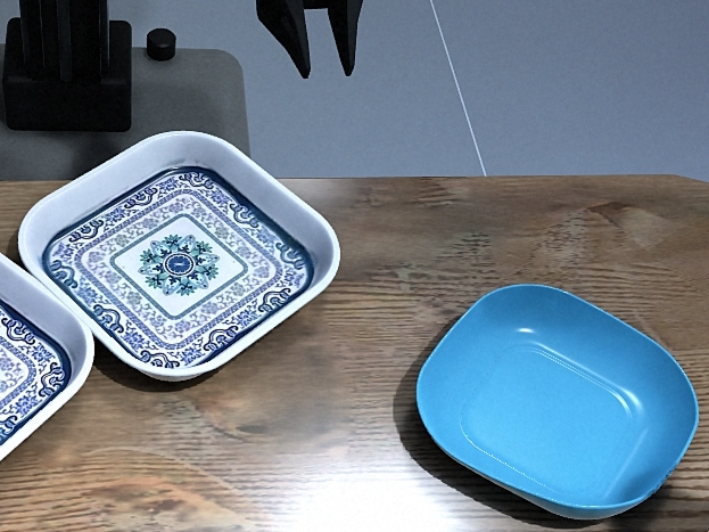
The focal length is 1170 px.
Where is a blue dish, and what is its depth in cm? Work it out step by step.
Position in the image: (580, 452)
Edges: (443, 336), (674, 468)
Span in pixels = sqrt((674 - 443)^2 + (468 - 336)^2) = 266 px
Physical span: about 13.3 cm
Depth = focal length * physical span / span in pixels = 1170 * 13.3 / 266 = 58.5 cm
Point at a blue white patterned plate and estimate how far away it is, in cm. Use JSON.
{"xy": [155, 279], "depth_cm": 65.5}
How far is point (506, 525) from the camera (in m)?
0.584
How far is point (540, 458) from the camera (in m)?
0.605
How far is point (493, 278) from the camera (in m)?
0.688
